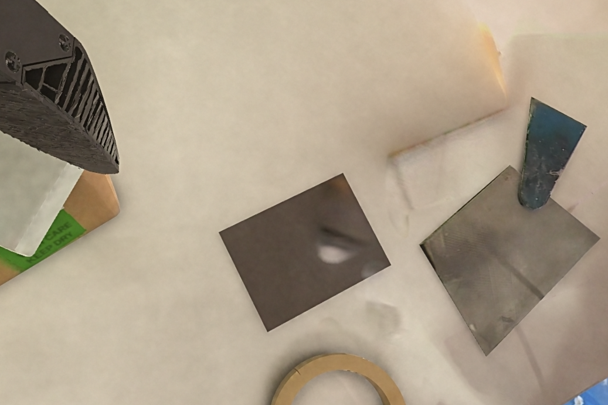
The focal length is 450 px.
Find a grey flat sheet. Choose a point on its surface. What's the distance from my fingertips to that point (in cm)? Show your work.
Where the fingertips would meet: at (123, 291), depth ≈ 19.3 cm
Grey flat sheet: at (497, 276), depth ≈ 35.8 cm
Ahead = object depth − fingertip depth = 35.8 − 19.3 = 16.5 cm
Right of the fingertips ≈ 23.6 cm
Down from the fingertips ≈ 0.2 cm
Distance = √(ahead² + right² + down²) = √(16.5² + 23.6² + 0.2²) = 28.8 cm
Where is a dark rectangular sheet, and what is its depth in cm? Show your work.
Position in the image: (300, 232)
Edge pixels: (242, 282), (367, 219)
Size in pixels = √((367 − 242)² + (282 − 219)²) = 140 px
Physical size ≈ 10.8 cm
Depth = focal length × physical size ÷ size in pixels = 450 × 10.8 ÷ 140 = 34.7 cm
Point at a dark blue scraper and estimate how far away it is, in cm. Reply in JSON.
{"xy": [557, 146], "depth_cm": 38.7}
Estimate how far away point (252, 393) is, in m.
0.317
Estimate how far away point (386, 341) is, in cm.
33.8
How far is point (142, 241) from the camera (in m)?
0.324
